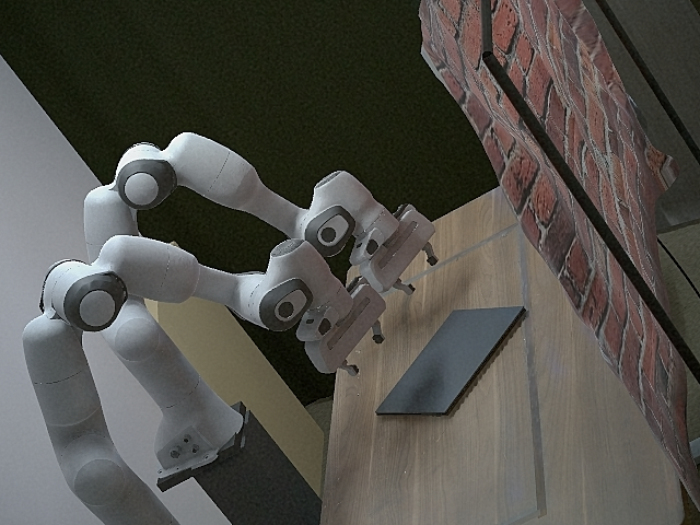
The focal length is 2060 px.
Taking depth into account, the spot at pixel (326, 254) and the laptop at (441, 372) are 0.4 metres apart.
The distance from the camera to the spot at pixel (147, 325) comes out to 4.2 metres.
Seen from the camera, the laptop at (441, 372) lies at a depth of 4.1 metres.
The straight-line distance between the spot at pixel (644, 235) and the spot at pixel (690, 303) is 1.5 metres.
